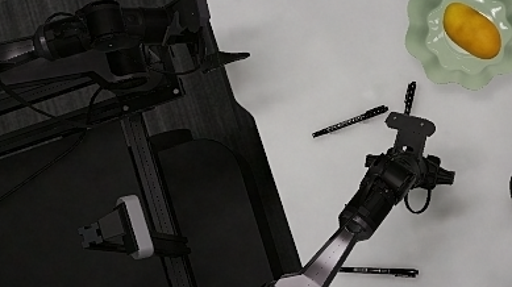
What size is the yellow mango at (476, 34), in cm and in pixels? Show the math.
Real size: about 11.7 cm
Endpoints: (444, 13), (500, 50)
Size in the image = sqrt((500 - 444)^2 + (50 - 13)^2) = 67 px
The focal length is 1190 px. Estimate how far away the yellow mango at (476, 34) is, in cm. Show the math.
Depth = focal length * real size / size in the image = 1190 * 11.7 / 67 = 207.8 cm
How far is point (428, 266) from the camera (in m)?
2.060
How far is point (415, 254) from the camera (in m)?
2.064
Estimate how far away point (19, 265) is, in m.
2.124
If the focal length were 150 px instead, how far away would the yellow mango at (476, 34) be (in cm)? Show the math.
Depth = focal length * real size / size in the image = 150 * 11.7 / 67 = 26.2 cm
